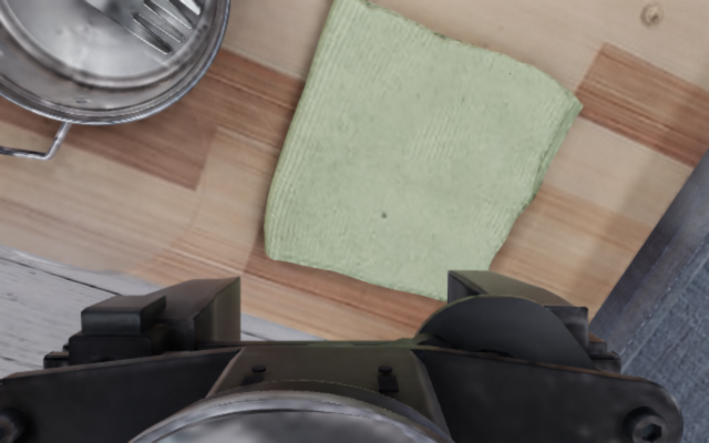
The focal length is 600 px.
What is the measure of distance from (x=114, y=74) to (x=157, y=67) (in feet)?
0.055

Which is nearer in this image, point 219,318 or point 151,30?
point 219,318

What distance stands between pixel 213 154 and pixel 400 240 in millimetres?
85

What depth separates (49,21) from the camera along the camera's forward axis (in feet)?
0.712

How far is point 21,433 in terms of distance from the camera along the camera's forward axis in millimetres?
85

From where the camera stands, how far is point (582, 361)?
0.095 metres

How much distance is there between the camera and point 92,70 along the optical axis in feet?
0.738

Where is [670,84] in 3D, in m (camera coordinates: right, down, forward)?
(0.127, -0.055, 0.240)

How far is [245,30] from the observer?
0.223 meters

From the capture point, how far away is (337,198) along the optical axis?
0.241 m

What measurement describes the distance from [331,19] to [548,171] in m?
0.111

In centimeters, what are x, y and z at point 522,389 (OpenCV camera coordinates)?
(2.4, 2.4, 8.5)

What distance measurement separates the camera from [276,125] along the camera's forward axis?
23.9 cm

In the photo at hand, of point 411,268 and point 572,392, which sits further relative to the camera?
point 411,268

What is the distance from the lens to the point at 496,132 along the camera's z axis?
0.780 ft

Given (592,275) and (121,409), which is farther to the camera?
(592,275)

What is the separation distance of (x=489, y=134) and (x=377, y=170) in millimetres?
47
